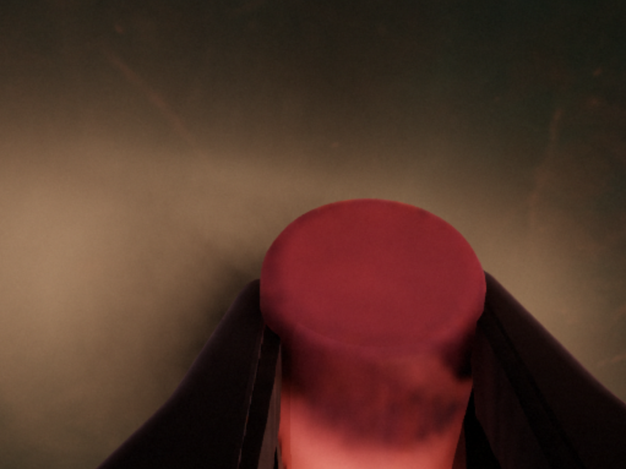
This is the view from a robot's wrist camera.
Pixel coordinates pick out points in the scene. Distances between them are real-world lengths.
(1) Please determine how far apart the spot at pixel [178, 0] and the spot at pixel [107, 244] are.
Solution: 6.1 centimetres
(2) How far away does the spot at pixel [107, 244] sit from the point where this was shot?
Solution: 21.5 centimetres
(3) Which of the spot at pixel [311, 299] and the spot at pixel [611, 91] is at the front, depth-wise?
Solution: The spot at pixel [311, 299]
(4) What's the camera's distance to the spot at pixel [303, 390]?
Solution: 9.7 centimetres
